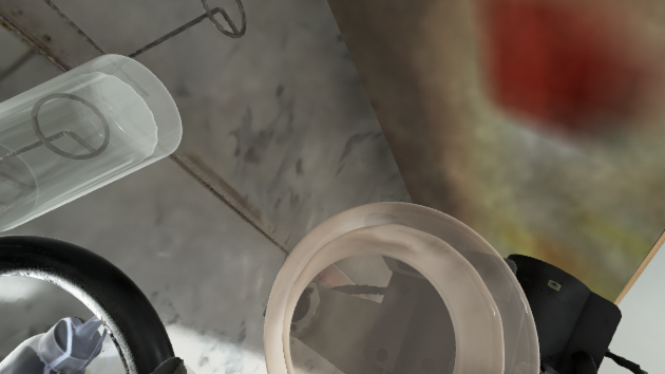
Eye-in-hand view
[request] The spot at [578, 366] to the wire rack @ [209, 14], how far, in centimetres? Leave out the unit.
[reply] 30.0
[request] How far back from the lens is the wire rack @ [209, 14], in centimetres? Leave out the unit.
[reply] 19.0
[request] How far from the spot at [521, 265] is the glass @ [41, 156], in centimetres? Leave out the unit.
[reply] 29.3
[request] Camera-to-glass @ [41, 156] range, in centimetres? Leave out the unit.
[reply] 16.2
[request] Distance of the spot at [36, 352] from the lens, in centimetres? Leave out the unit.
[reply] 25.0
